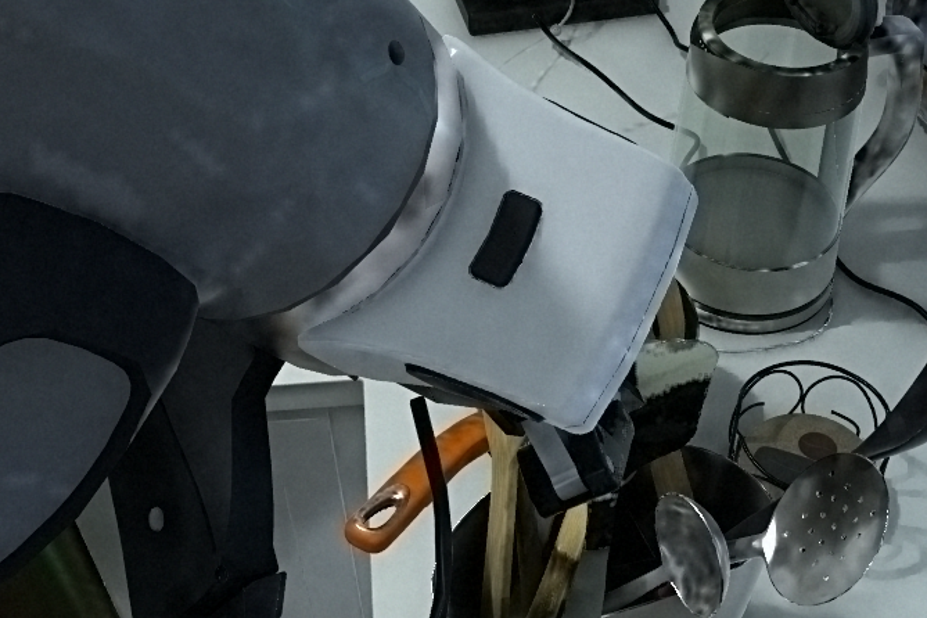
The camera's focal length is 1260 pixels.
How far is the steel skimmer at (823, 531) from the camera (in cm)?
69.5
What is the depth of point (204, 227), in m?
0.239
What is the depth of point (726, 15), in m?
0.956
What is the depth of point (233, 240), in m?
0.248
